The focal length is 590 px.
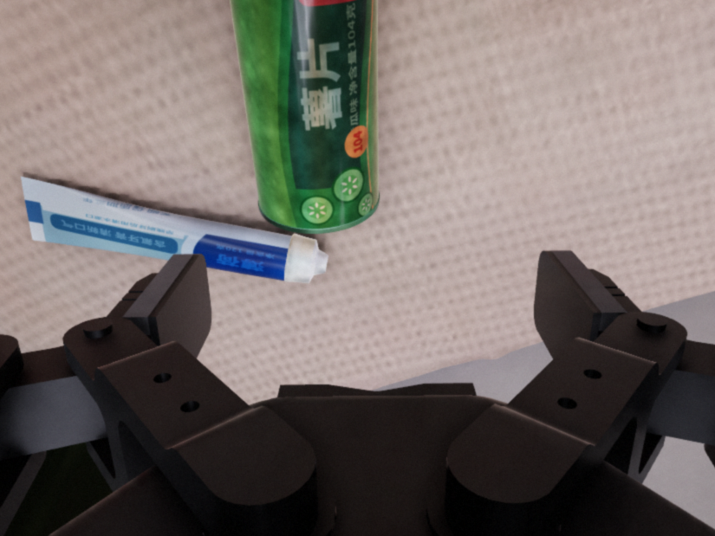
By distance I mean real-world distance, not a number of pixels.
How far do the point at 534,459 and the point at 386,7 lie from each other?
0.285 meters

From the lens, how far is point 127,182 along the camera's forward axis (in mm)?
367

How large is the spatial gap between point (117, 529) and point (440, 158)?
0.312 meters

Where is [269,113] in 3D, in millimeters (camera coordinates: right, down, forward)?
(-41, -72, 272)

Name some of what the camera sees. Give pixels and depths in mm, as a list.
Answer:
- green chips can (333,51): 253 mm

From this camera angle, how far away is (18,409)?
103 millimetres

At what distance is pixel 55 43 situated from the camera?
31.6 cm

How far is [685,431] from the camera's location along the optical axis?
0.350ft

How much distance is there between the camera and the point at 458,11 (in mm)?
304

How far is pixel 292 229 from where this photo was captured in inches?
12.11

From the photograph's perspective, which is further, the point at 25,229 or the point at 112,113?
the point at 25,229

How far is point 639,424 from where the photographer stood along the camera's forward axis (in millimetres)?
89

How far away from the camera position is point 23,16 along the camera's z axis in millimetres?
308

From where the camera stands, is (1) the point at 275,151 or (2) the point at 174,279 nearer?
(2) the point at 174,279

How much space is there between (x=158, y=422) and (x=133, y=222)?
313 mm

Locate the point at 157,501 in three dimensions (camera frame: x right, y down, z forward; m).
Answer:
(-0.024, 0.028, 0.072)

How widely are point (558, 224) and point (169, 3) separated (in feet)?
0.869

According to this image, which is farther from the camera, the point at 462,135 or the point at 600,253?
the point at 600,253
